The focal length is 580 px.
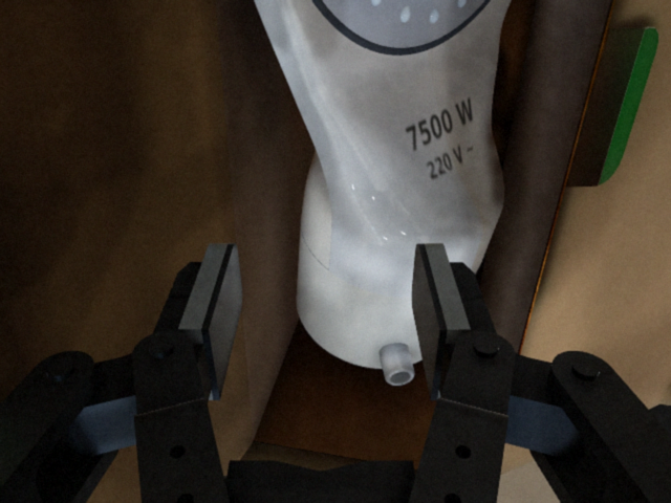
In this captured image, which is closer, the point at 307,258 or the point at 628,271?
the point at 628,271

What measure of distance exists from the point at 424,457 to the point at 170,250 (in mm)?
128

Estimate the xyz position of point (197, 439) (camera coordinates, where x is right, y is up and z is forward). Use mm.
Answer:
(-22, -30, 93)

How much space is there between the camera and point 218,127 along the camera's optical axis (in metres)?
0.200

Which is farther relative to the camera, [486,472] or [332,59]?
[332,59]

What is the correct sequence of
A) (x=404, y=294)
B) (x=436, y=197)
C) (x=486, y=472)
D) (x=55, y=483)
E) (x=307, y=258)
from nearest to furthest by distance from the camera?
(x=486, y=472) → (x=55, y=483) → (x=436, y=197) → (x=404, y=294) → (x=307, y=258)

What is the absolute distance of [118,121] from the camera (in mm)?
157

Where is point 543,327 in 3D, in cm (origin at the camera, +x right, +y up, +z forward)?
(8.3, -3.0, 23.1)

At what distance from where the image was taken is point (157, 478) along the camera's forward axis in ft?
0.286

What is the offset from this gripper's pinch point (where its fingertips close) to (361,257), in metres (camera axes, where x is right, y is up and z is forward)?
(0.014, 0.005, 0.103)

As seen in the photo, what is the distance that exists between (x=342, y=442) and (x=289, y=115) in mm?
169

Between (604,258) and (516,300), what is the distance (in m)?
0.042

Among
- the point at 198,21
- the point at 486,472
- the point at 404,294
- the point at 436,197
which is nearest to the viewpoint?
the point at 486,472

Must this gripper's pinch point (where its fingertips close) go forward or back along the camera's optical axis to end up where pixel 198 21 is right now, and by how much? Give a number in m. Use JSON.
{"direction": "forward", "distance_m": 0.019}

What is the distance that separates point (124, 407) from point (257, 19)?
0.163 m

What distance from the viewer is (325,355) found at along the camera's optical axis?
351 mm

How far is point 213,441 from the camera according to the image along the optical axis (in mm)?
93

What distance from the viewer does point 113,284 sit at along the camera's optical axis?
17.0cm

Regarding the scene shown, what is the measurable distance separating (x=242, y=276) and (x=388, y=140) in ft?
0.271

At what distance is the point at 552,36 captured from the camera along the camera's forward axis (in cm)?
24.5

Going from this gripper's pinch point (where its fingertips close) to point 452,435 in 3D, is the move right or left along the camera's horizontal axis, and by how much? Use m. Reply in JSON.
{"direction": "right", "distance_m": 0.021}

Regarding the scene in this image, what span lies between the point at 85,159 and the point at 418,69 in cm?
14.8

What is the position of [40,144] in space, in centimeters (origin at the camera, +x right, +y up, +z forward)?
(-6.8, 2.5, 13.4)

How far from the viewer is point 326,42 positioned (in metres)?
0.201

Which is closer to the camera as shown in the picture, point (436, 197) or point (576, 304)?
point (576, 304)

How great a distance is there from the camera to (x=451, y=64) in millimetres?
259

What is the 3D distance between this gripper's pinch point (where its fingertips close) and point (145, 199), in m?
0.062
